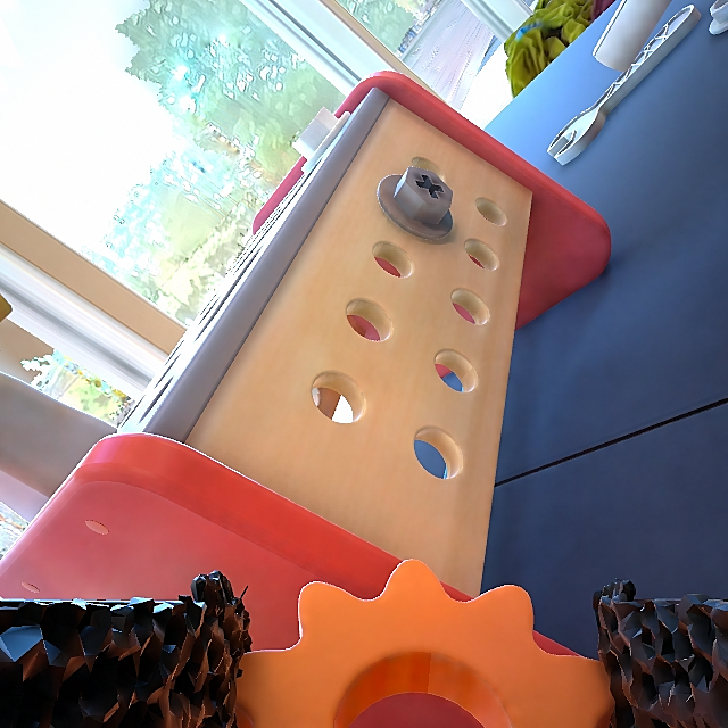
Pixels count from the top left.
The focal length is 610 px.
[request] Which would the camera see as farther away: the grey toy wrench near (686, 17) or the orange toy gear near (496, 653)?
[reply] The grey toy wrench is the more distant one.
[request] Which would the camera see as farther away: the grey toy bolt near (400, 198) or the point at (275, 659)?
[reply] The grey toy bolt near (400, 198) is the more distant one.
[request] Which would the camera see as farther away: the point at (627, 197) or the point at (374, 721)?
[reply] The point at (627, 197) is the more distant one.
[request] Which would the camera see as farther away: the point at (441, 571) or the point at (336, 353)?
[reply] The point at (336, 353) is the more distant one.
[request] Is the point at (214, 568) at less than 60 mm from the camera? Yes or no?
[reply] no
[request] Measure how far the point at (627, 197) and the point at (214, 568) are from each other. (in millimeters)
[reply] About 320 mm, straight-line.
